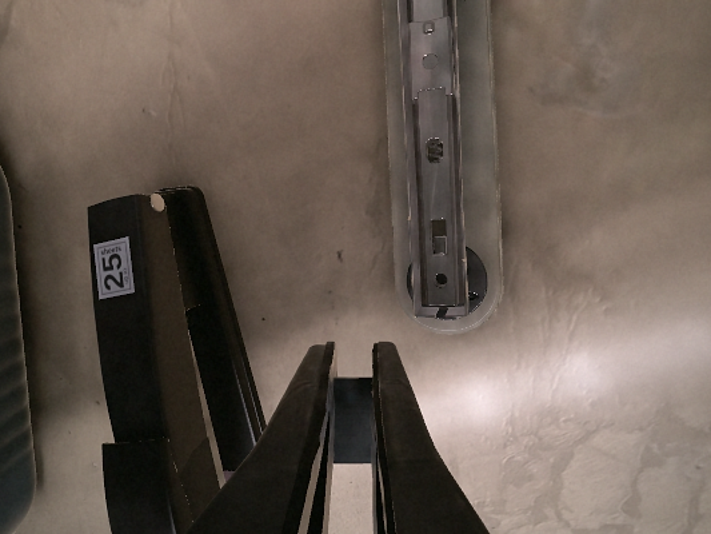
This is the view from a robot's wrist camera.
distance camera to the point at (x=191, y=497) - 6.0 inches.
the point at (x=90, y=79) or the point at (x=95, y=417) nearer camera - The point at (x=90, y=79).
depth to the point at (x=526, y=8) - 5.4 inches.
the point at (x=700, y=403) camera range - 5.6 inches.
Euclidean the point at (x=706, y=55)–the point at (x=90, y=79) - 8.7 inches.
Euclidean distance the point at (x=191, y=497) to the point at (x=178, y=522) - 0.4 inches.
